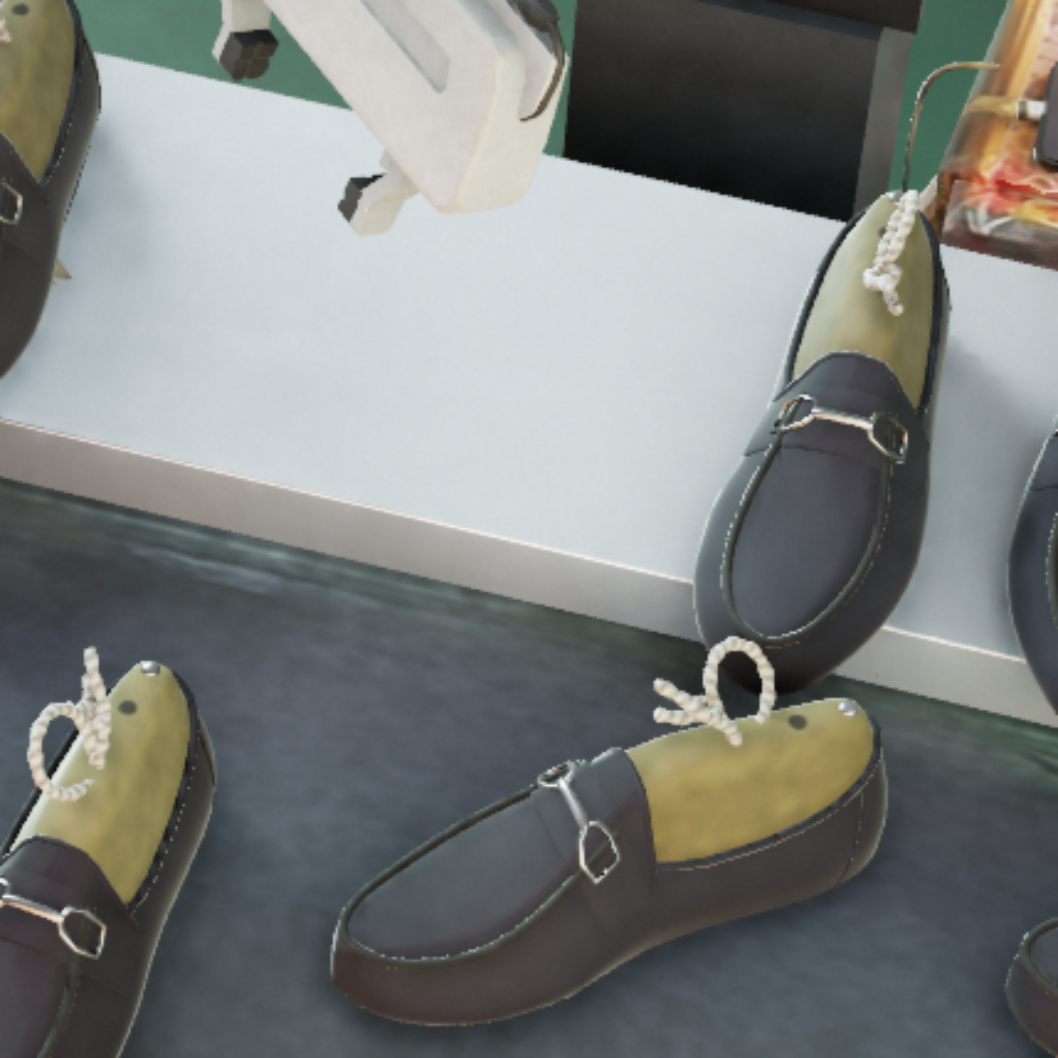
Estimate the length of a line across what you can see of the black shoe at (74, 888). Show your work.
Physical span ≈ 7.1 cm
Endpoints: (0, 852), (162, 932)
Span in pixels = √((162 - 0)² + (932 - 852)²) = 181 px
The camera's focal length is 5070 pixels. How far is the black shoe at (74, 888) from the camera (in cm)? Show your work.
Distance = focal length × physical span / span in pixels = 5070 × 7.1 / 181 = 198.9 cm
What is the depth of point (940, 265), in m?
2.120
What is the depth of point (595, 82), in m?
2.361
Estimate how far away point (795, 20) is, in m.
2.296
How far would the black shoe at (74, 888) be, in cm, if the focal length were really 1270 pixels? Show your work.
Distance = focal length × physical span / span in pixels = 1270 × 7.1 / 181 = 49.8 cm
